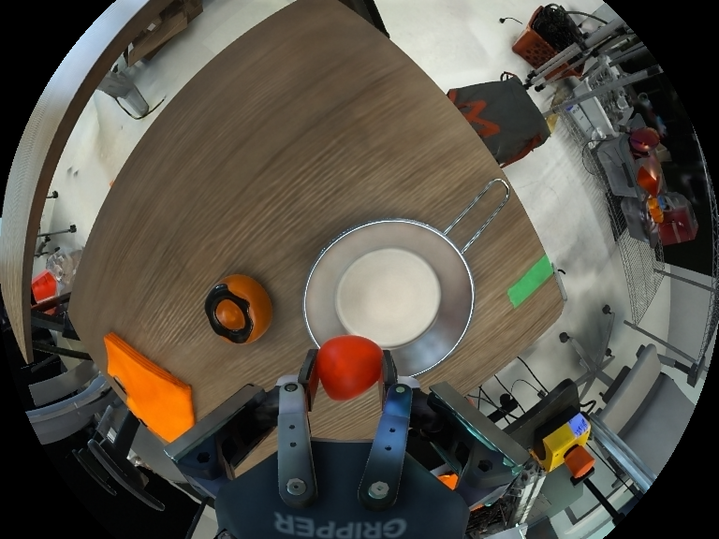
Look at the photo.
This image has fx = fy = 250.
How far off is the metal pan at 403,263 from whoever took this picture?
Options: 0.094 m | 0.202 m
0.202 m
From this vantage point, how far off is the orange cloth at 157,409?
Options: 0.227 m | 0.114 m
0.227 m
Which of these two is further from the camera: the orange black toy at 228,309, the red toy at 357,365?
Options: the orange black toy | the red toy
the orange black toy
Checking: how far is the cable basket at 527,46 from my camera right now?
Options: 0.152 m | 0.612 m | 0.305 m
0.612 m
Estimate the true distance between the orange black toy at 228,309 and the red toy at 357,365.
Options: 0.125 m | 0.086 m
0.125 m
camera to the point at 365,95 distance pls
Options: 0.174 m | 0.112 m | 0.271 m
0.174 m
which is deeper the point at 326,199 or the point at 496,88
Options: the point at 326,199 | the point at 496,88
the point at 496,88
